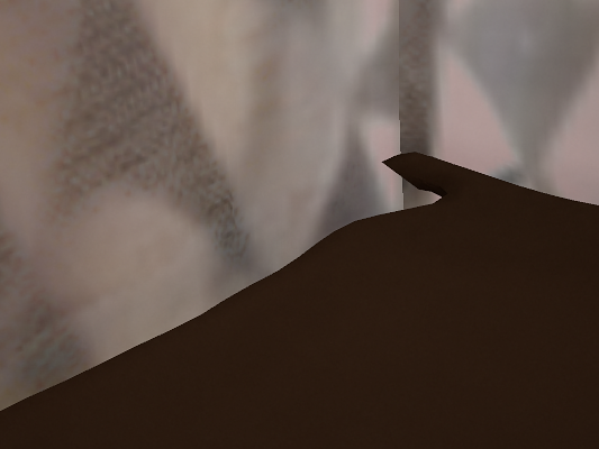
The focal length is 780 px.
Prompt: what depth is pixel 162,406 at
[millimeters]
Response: 128

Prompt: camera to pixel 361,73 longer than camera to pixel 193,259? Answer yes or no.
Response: yes

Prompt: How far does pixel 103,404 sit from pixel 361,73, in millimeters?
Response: 132

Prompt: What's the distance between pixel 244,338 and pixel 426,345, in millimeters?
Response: 33

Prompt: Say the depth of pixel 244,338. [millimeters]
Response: 145

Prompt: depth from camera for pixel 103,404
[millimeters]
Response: 130

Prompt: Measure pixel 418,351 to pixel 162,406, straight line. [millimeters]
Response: 45

